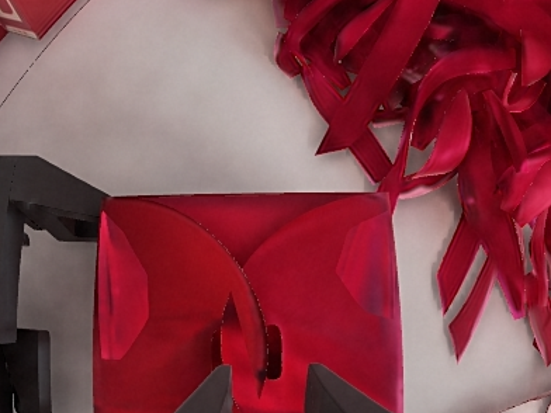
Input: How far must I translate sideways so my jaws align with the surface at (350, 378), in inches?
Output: right by 1 inch
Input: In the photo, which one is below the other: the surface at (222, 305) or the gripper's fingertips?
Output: the gripper's fingertips
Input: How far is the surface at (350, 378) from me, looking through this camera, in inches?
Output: 4 inches
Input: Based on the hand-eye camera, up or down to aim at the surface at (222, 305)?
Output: up
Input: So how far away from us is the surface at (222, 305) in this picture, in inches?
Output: 4 inches
